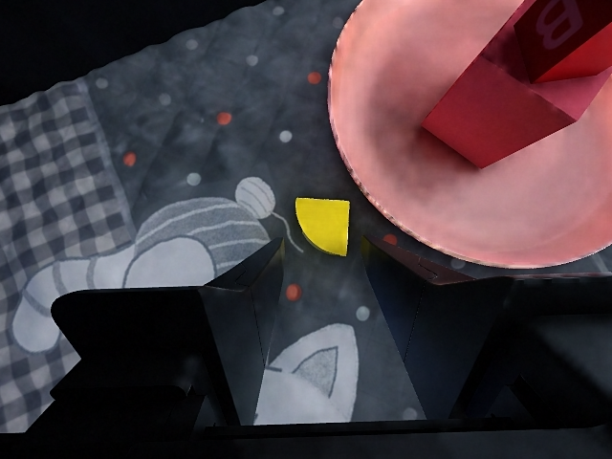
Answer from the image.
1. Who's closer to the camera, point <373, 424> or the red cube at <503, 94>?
From the camera's viewpoint, the closer of point <373, 424> and the red cube at <503, 94> is point <373, 424>.
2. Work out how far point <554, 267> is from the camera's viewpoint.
The camera is separated from point <554, 267> by 13.5 centimetres.
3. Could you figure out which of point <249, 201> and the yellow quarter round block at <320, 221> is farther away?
Of point <249, 201> and the yellow quarter round block at <320, 221>, the one with the larger depth is point <249, 201>.
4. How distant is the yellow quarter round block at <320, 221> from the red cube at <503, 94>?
From the red cube at <503, 94> to the yellow quarter round block at <320, 221> it is 10.5 centimetres.
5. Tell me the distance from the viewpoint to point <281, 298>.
The depth of point <281, 298> is 13.0 centimetres.
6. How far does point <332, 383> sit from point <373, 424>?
Straight-line distance, point <373, 424> to point <332, 383>: 10.2 centimetres.
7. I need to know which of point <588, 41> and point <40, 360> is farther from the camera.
Seen from the camera, of point <588, 41> and point <40, 360> the further one is point <40, 360>.
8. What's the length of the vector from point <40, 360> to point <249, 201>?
Point <40, 360> and point <249, 201> are 15.8 centimetres apart.
